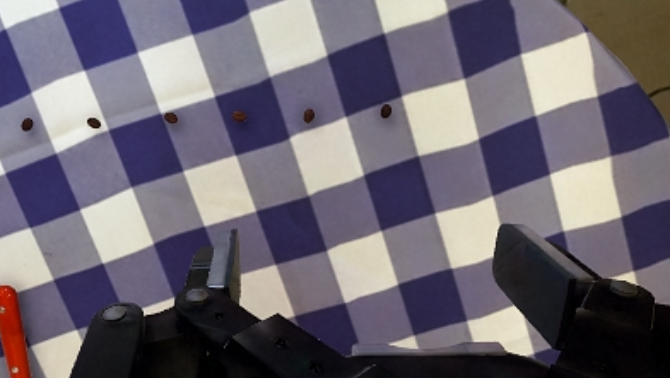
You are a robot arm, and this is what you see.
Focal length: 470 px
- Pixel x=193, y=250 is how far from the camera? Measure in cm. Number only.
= 33.0
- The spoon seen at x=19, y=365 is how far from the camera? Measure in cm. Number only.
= 31.7
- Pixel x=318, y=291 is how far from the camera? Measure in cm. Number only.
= 35.1
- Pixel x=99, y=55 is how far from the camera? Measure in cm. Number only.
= 29.3
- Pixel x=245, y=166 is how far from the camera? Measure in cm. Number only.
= 32.4
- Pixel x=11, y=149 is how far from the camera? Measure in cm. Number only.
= 29.5
